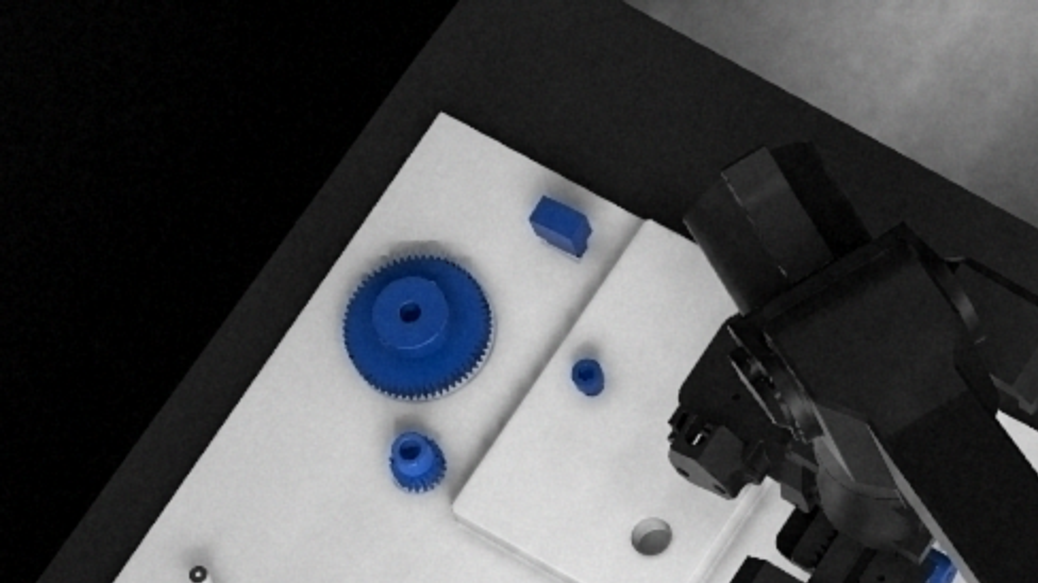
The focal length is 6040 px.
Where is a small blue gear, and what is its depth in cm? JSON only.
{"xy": [411, 464], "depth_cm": 248.6}
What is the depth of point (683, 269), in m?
2.506
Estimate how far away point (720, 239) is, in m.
2.250
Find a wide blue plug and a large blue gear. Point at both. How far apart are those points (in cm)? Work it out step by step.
Wide blue plug: pixel (560, 218), depth ≈ 251.0 cm
Large blue gear: pixel (413, 345), depth ≈ 250.6 cm
Offset across the image ≈ 8.1 cm
Depth offset = 251.0 - 250.6 = 0.4 cm
Total distance = √(offset across the image² + depth offset²) = √(8.1² + 0.4²) = 8.1 cm
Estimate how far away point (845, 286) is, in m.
2.167
